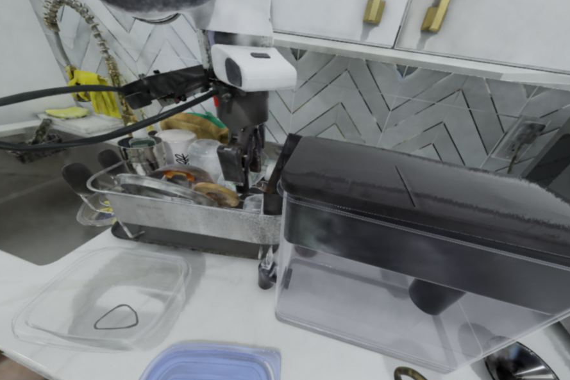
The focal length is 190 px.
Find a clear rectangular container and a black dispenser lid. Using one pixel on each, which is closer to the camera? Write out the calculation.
Clear rectangular container: at (70, 300), depth ≈ 25.5 cm
Black dispenser lid: at (351, 186), depth ≈ 16.0 cm
Compare the depths: 16.0 < 25.5
Closer: black dispenser lid
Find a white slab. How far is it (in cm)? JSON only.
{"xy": [93, 120], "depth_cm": 82.1}
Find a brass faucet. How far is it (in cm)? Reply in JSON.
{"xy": [114, 74], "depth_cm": 62.3}
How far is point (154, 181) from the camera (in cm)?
27.4
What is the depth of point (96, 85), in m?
0.174
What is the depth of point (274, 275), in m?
0.312
